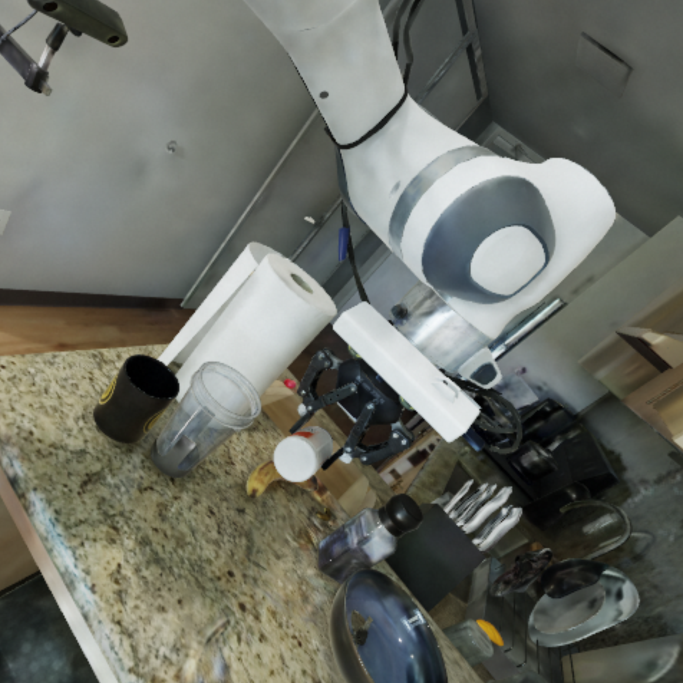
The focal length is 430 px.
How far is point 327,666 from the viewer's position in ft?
1.730

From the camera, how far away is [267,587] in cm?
54.6

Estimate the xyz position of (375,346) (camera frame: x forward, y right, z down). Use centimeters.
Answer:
(36.0, 2.2, 0.7)

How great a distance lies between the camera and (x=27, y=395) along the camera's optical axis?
482 millimetres

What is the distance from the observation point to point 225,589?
0.497m

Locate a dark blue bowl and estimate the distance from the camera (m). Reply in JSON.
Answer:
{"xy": [399, 630], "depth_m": 0.638}

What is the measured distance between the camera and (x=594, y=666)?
111.1 cm

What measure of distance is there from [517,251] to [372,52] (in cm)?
16.7

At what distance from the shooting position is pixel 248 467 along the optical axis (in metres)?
0.699

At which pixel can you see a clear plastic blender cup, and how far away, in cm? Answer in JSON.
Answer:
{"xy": [201, 416], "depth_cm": 50.6}

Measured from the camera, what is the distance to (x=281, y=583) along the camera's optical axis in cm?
57.0

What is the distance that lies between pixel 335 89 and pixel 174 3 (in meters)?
1.661

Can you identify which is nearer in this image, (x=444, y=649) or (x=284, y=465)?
(x=284, y=465)

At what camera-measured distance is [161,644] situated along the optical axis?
0.392 meters

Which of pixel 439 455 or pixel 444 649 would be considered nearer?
pixel 444 649

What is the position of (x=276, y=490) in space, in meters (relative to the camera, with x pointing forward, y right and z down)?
(0.708, -0.117, 0.258)

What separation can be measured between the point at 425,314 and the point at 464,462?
65.59 inches

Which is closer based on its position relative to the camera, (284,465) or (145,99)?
(284,465)

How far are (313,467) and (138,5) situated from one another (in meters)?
1.712
